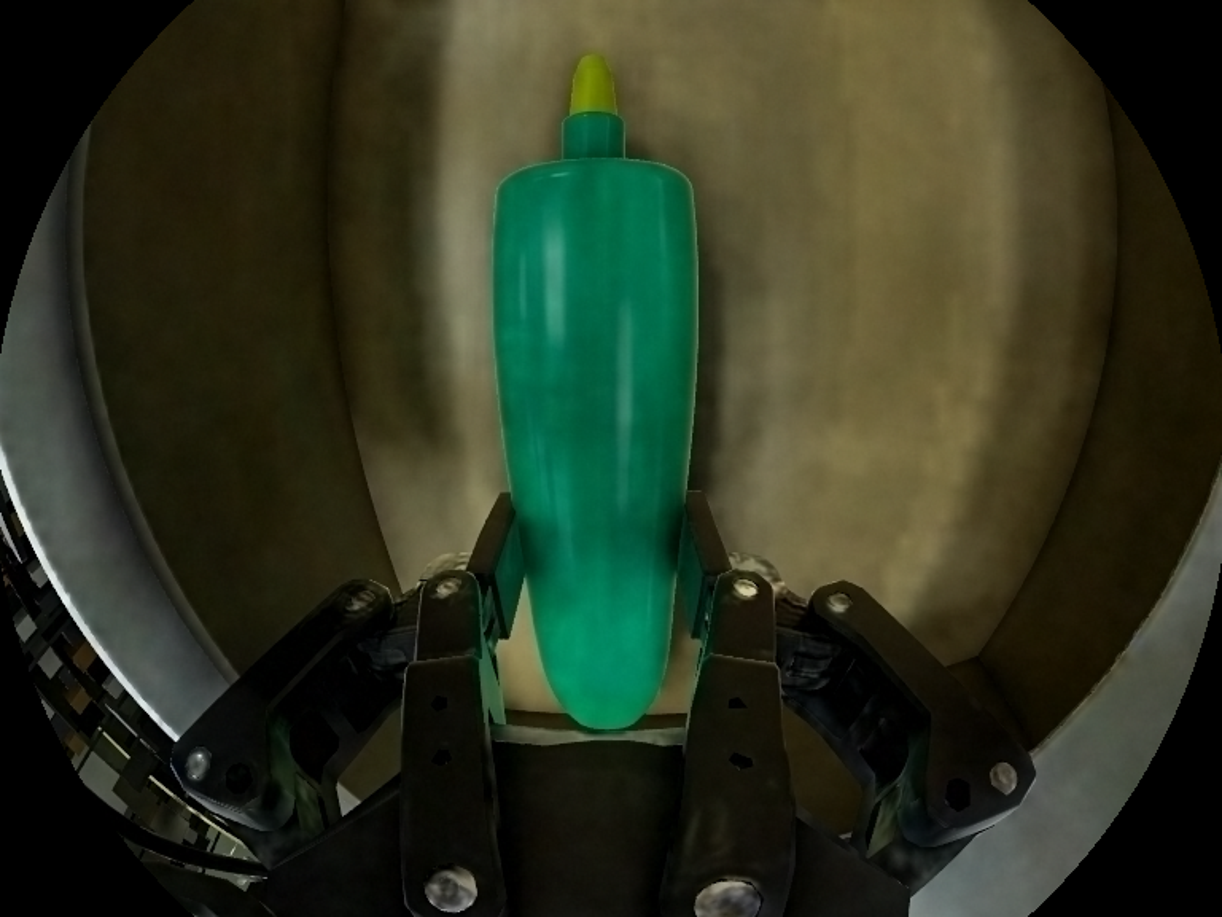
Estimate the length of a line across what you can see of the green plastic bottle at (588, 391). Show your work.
Actual size ≈ 4.4 cm
Opposite edges: (496, 391), (695, 391)
Size in the image = 695 - 496 = 199 px
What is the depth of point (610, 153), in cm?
7.1
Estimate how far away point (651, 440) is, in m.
0.090
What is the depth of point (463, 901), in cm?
2.4
